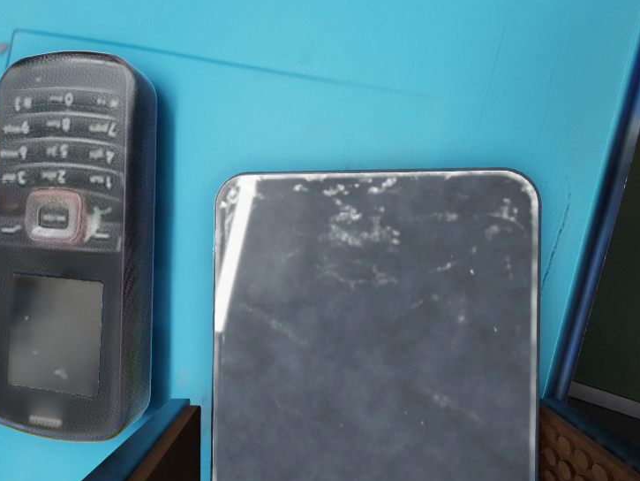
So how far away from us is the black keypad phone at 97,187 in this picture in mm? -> approx. 81 millimeters
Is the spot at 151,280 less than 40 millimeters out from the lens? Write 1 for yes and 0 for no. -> 0
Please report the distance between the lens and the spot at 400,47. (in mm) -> approx. 82 millimeters
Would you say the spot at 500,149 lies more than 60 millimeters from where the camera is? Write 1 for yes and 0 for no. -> 1
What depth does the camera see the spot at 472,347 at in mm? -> approx. 71 millimeters
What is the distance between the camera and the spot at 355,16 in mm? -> approx. 84 millimeters
